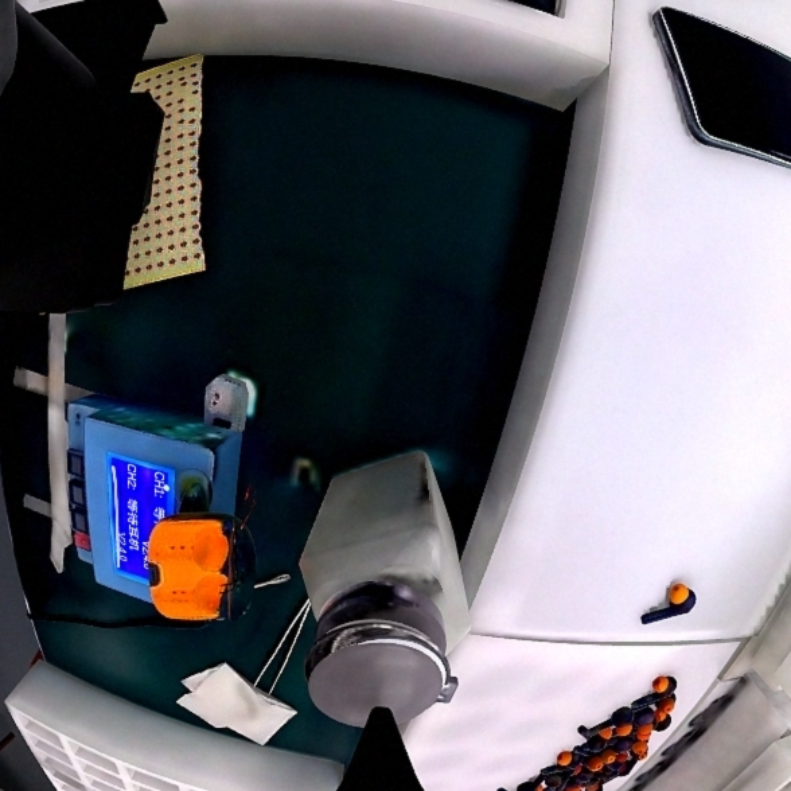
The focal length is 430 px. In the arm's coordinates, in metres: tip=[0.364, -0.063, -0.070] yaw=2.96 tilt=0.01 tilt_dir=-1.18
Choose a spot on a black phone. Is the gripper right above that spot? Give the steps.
Black phone: at (720, 100)
Where the gripper would land: (381, 702)
Error right in the picture ≈ 0.160 m
Error up in the picture ≈ 0.221 m
Picture right, in the arm's axes = (cos(yaw), sin(yaw)) = (cos(2.96), sin(2.96)) = (-0.984, 0.181)
Picture up, in the arm's axes = (-sin(yaw), cos(yaw)) = (-0.181, -0.984)
Move = error right × picture right + error up × picture up = 0.160 × (-0.984, 0.181) + 0.221 × (-0.181, -0.984) = (-0.197, -0.189) m
Goal = tip + move = (0.364, -0.063) + (-0.197, -0.189) = (0.167, -0.252) m
Distance to move = √((-0.197)² + (-0.189)²) = 0.273 m
Lined up (within 0.02 m)? 0.273 ≥ 0.02, so no
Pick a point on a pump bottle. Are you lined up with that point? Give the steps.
Pump bottle: at (408, 517)
Where the gripper would land: (381, 702)
Error right in the picture ≈ 0.010 m
Error up in the picture ≈ 0.031 m
Picture right, in the arm's axes = (cos(yaw), sin(yaw)) = (cos(2.96), sin(2.96)) = (-0.984, 0.181)
Picture up, in the arm's axes = (-sin(yaw), cos(yaw)) = (-0.181, -0.984)
Move = error right × picture right + error up × picture up = 0.010 × (-0.984, 0.181) + 0.031 × (-0.181, -0.984) = (-0.015, -0.029) m
Goal = tip + move = (0.364, -0.063) + (-0.015, -0.029) = (0.349, -0.092) m
Distance to move = √((-0.015)² + (-0.029)²) = 0.033 m
Lined up (within 0.02 m)? 0.033 ≥ 0.02, so no
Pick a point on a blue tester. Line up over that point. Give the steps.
Blue tester: at (151, 548)
Where the gripper would land: (381, 702)
Error right in the picture ≈ -0.096 m
Error up in the picture ≈ 0.014 m
Picture right, in the arm's axes = (cos(yaw), sin(yaw)) = (cos(2.96), sin(2.96)) = (-0.984, 0.181)
Picture up, in the arm's axes = (-sin(yaw), cos(yaw)) = (-0.181, -0.984)
Move = error right × picture right + error up × picture up = -0.096 × (-0.984, 0.181) + 0.014 × (-0.181, -0.984) = (0.092, -0.031) m
Goal = tip + move = (0.364, -0.063) + (0.092, -0.031) = (0.456, -0.094) m
Distance to move = √(0.092² + (-0.031)²) = 0.097 m
Already lined up (within 0.02 m)? 0.097 ≥ 0.02, so no
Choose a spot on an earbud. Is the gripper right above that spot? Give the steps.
Earbud: at (686, 596)
Where the gripper would land: (381, 702)
Error right in the picture ≈ 0.166 m
Error up in the picture ≈ -0.034 m, ignoring height (the point only appears above the landing spot because of the viewpoint)
Picture right, in the arm's axes = (cos(yaw), sin(yaw)) = (cos(2.96), sin(2.96)) = (-0.984, 0.181)
Picture up, in the arm's axes = (-sin(yaw), cos(yaw)) = (-0.181, -0.984)
Move = error right × picture right + error up × picture up = 0.166 × (-0.984, 0.181) + (-0.034) × (-0.181, -0.984) = (-0.157, 0.064) m
Goal = tip + move = (0.364, -0.063) + (-0.157, 0.064) = (0.207, 0.001) m
Distance to move = √((-0.157)² + 0.064²) = 0.170 m
Lined up (within 0.02 m)? 0.170 ≥ 0.02, so no
